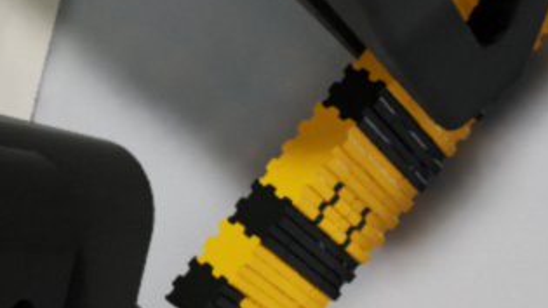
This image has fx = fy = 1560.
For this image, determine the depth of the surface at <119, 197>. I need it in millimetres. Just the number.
110
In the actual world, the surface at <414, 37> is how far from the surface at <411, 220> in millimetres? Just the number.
40
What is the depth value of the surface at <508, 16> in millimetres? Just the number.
197
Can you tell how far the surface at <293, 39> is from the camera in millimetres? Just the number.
236
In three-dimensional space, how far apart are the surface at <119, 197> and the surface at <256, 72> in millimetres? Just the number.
127
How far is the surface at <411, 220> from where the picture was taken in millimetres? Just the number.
214
